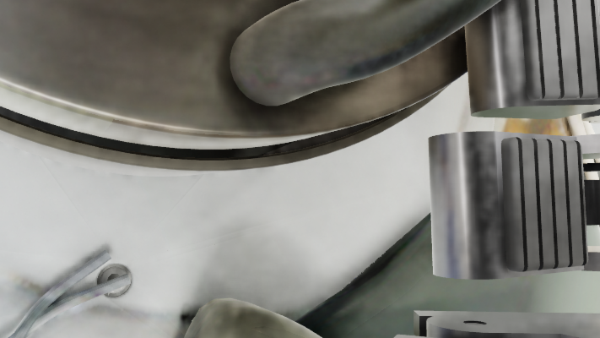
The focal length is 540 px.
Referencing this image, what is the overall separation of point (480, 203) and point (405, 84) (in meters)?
0.032

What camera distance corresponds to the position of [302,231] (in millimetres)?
184

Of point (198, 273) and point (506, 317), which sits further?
point (198, 273)

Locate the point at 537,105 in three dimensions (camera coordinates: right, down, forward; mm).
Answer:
(43, -12, 98)

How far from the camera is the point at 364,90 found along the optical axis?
10.1 centimetres

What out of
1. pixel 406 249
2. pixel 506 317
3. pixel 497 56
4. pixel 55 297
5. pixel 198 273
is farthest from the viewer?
pixel 406 249

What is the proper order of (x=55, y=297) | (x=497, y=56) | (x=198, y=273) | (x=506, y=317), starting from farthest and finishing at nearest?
(x=198, y=273), (x=55, y=297), (x=497, y=56), (x=506, y=317)

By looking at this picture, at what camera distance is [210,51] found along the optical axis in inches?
3.47

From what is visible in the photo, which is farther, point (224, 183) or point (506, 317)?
point (224, 183)

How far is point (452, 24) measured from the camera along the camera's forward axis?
0.280 ft

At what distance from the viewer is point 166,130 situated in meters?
0.085

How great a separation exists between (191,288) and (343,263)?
0.177 feet

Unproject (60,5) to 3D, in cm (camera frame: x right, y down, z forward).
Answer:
(-3.5, -2.4, 7.9)

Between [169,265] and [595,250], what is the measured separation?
0.381 ft

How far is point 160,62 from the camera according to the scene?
8.4 centimetres

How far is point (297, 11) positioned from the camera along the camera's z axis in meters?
0.080

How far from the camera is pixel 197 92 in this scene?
8.7 cm

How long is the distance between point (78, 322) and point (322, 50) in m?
0.118

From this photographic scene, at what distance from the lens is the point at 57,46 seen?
0.078 m

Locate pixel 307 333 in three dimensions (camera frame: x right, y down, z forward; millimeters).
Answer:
(2, 44, 144)

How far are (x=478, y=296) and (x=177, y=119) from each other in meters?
0.126

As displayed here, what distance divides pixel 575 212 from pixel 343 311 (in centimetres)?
9.9
